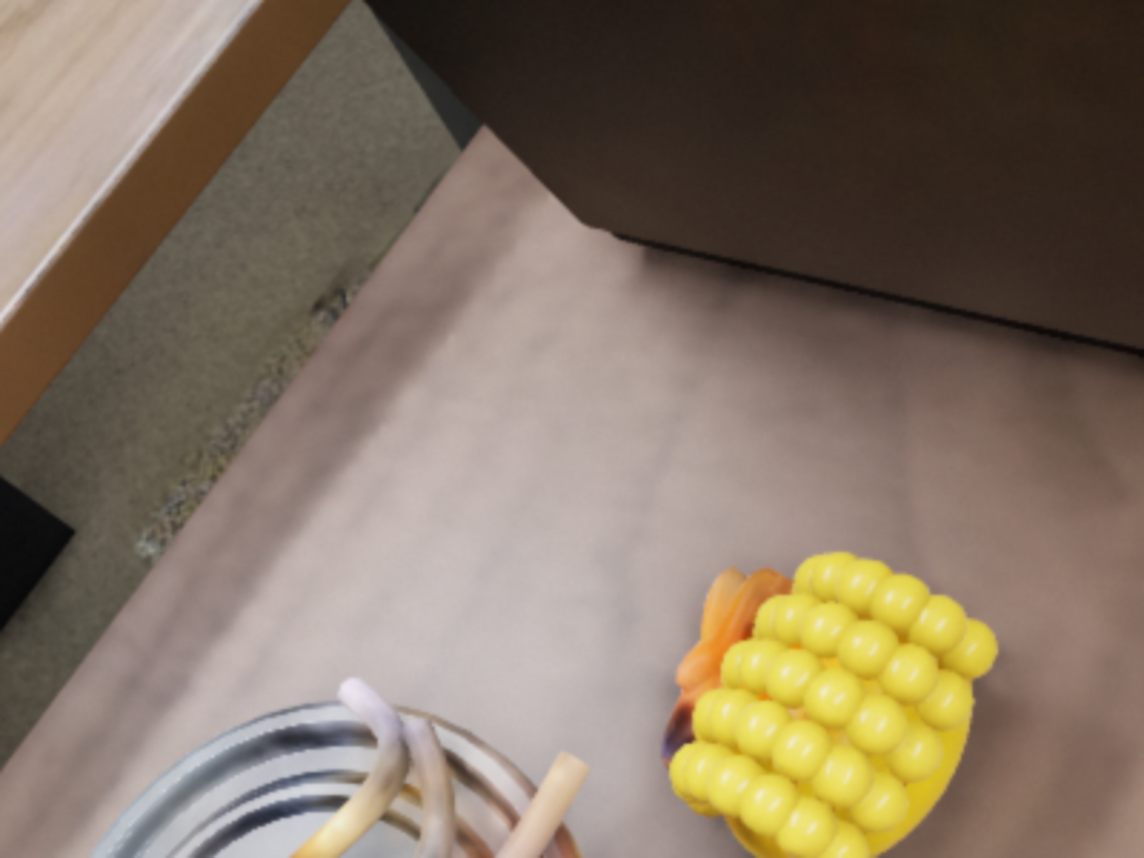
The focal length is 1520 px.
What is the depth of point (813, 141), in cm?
30.7
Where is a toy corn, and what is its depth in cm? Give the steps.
Location: (816, 790)
Opposite edges: (755, 857), (918, 581)
Apparent span = sqrt((918 - 755)^2 + (857 - 581)^2) = 321 px
Real span ≈ 6.6 cm
Distance from the camera = focal length * real span / apparent span = 1520 * 6.6 / 321 = 31.3 cm
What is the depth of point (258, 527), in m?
0.449
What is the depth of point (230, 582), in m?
0.445
